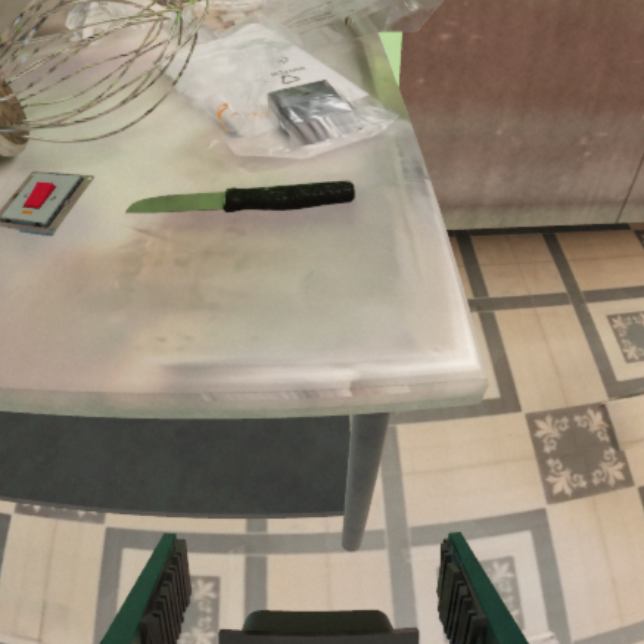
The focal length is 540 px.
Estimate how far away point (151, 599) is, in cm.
11.6
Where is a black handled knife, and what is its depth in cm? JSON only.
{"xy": [332, 196], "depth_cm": 47.9}
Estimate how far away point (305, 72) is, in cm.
65.6
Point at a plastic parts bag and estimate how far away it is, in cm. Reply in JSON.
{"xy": [258, 84], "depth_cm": 63.4}
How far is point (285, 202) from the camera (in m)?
0.47
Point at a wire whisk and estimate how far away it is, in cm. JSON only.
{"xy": [2, 130], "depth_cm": 50.7}
